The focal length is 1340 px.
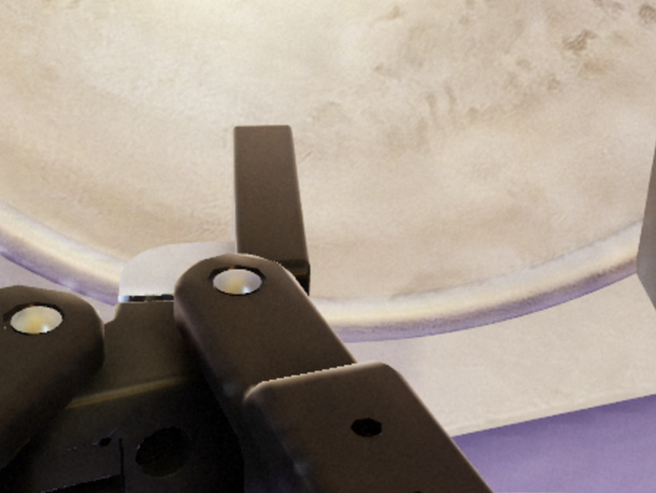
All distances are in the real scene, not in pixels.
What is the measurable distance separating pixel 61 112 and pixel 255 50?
4.4 centimetres

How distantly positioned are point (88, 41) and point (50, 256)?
51mm

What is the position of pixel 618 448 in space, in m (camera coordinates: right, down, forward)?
(0.075, 0.052, 0.349)

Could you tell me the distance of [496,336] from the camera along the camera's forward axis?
33.1 cm

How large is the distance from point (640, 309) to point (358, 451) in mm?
246

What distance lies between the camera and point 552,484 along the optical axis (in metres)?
0.34

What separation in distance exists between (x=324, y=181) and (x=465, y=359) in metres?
0.09

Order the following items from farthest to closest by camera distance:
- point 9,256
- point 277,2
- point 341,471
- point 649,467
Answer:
point 649,467, point 277,2, point 9,256, point 341,471

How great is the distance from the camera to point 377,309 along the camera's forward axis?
23.4 centimetres

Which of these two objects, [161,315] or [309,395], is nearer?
[309,395]

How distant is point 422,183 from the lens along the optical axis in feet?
0.84

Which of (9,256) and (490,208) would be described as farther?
(490,208)

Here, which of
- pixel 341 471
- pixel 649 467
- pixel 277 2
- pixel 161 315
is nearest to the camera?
pixel 341 471

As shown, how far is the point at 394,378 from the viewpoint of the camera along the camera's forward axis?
0.10 metres

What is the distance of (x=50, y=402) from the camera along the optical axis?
4.34 inches

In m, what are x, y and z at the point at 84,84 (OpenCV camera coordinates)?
(-0.046, -0.030, 0.250)

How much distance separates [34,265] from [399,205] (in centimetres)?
7.0

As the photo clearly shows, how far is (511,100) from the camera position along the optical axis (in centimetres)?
26.1

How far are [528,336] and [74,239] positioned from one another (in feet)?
0.47

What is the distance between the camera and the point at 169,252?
139mm

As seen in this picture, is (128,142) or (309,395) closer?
(309,395)

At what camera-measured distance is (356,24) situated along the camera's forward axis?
0.27 metres

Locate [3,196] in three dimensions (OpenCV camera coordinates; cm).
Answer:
(-5.4, -0.8, 22.1)
